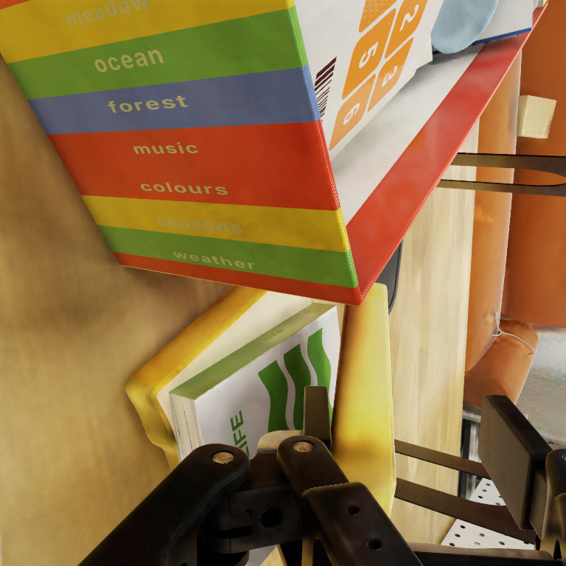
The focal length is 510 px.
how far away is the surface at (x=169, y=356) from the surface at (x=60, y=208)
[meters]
~0.07 m
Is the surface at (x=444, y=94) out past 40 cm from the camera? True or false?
False
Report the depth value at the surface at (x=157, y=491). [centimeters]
~10 cm
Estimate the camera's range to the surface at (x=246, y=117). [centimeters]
~11 cm
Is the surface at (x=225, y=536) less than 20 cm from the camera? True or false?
True
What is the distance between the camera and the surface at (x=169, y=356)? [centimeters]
~20 cm
